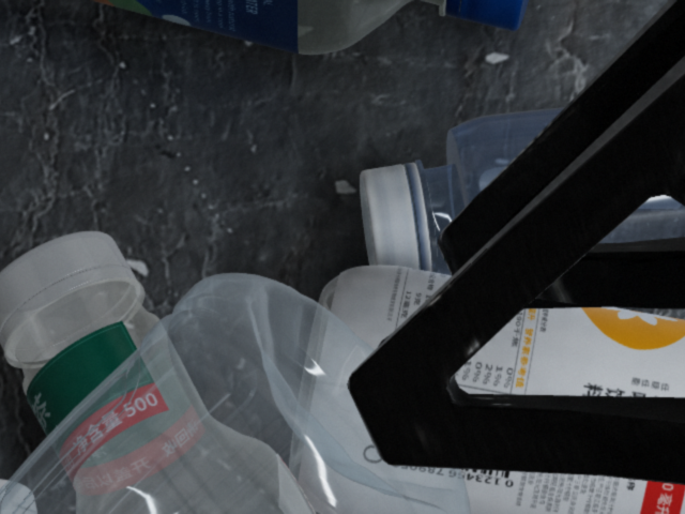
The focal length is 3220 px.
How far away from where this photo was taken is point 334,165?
908 millimetres

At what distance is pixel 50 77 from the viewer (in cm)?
91.8

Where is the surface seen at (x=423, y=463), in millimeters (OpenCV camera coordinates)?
(12, 30, 472)

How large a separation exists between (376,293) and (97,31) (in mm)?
150

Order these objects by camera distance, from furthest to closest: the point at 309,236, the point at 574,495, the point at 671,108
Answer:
1. the point at 309,236
2. the point at 574,495
3. the point at 671,108

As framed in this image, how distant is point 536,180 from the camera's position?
1.822ft

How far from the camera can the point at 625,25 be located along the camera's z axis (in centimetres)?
92.6

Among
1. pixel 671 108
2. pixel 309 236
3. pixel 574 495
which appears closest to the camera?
pixel 671 108

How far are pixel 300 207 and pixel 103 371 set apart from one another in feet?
0.323

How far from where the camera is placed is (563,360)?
0.810 m

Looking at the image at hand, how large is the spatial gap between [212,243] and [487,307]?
0.441m

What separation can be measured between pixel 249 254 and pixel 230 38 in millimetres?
68

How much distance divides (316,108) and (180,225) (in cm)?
5.2

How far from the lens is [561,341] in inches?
32.05

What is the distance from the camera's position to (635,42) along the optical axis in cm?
54.9

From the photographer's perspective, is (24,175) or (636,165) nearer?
(636,165)

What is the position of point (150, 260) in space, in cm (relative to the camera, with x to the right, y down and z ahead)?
(-5.3, 0.1, 89.6)

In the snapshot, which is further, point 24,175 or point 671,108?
point 24,175

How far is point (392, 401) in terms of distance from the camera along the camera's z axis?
0.471m

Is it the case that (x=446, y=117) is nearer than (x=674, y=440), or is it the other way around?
(x=674, y=440)

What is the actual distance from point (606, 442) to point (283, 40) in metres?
0.455

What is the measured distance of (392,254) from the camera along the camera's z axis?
2.814ft

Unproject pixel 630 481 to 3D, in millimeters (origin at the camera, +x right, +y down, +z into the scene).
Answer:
(72, 56, 806)
